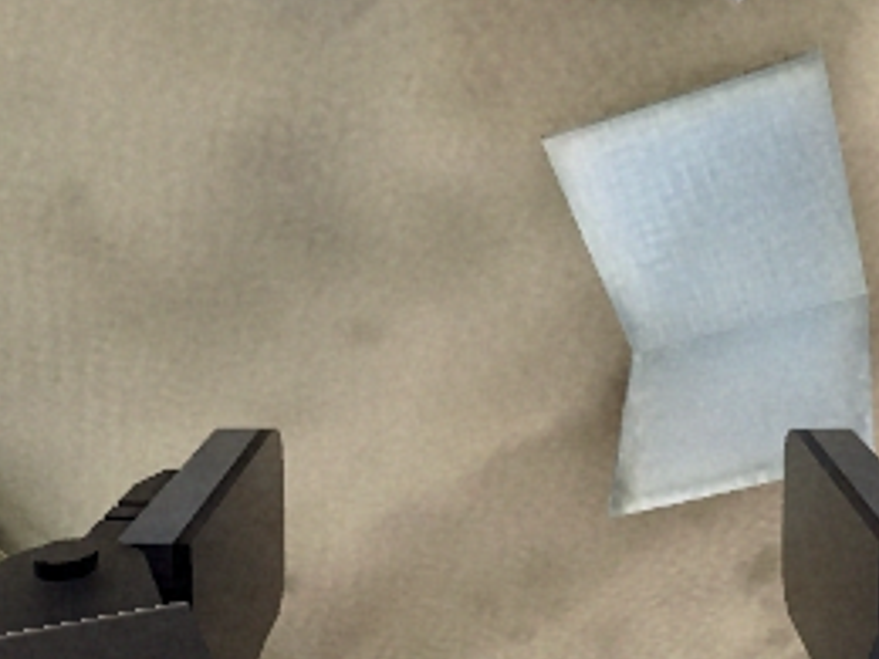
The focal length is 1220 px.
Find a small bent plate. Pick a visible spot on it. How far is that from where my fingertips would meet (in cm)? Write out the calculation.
Where the fingertips would meet: pixel (533, 517), depth ≈ 14.0 cm
Small bent plate: pixel (779, 292), depth ≈ 18.0 cm
Ahead = object depth - fingertip depth = 18.0 - 14.0 = 4.0 cm
Right of the fingertips ≈ 3.7 cm
Down from the fingertips ≈ -2.2 cm
Total distance = √(ahead² + right² + down²) = √(4.0² + 3.7² + (-2.2)²) = 5.9 cm
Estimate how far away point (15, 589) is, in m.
0.093
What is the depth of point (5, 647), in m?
0.073
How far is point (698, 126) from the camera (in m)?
0.168
